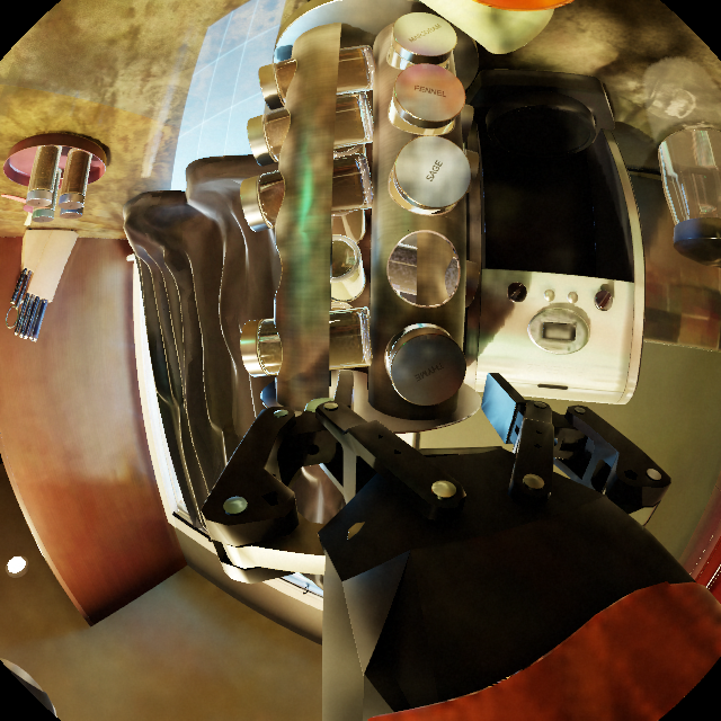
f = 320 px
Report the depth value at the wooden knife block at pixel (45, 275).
584 millimetres or so.
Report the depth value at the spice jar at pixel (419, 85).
139 millimetres or so.
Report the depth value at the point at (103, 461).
890 millimetres or so.
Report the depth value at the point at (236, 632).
899 millimetres or so.
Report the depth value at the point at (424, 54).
138 millimetres or so.
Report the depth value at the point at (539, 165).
343 millimetres or so.
